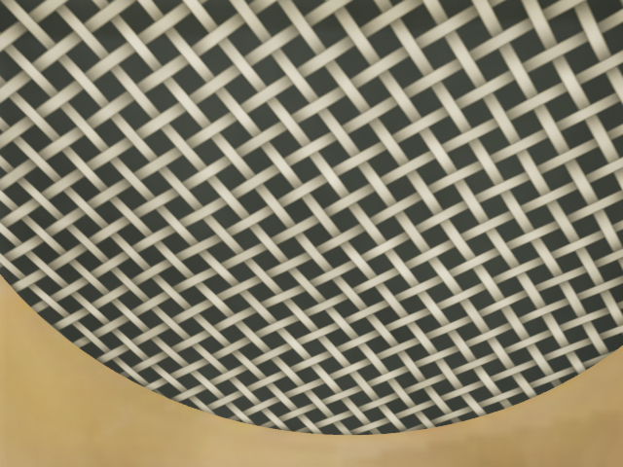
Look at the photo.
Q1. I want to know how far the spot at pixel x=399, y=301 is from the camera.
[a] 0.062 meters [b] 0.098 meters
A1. b

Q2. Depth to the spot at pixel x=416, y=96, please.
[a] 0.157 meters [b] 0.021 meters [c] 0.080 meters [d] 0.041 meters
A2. c

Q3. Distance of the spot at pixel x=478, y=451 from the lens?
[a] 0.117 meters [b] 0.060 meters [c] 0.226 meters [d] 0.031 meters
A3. a

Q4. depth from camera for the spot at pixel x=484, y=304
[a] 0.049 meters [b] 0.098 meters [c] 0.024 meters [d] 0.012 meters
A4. b

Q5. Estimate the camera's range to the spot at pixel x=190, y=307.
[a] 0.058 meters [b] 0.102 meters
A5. b

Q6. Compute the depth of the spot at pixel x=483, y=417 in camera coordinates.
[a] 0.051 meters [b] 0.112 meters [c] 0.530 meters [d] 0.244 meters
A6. b

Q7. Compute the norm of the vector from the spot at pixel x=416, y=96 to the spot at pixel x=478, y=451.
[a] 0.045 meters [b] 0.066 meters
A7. b

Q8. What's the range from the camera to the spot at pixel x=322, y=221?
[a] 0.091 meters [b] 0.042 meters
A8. a

